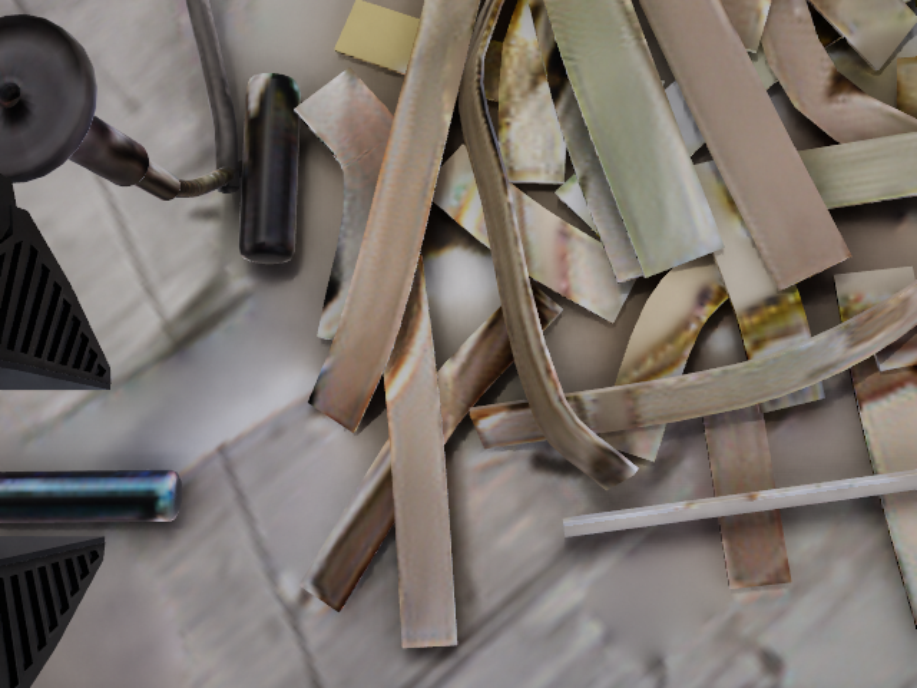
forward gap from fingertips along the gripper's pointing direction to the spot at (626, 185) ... 3.1 centimeters
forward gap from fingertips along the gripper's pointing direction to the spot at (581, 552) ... 3.9 centimeters
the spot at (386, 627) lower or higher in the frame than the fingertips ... Lower
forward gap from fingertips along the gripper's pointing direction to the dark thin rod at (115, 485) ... 3.5 centimeters
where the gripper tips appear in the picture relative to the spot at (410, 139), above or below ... Below
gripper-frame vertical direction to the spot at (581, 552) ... Down
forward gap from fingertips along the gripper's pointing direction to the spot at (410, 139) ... 3.7 centimeters
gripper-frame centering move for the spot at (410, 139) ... Right 6.7 centimeters, up 7.3 centimeters
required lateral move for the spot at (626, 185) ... Right
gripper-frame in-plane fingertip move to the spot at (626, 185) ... Right 11.6 centimeters, up 6.1 centimeters
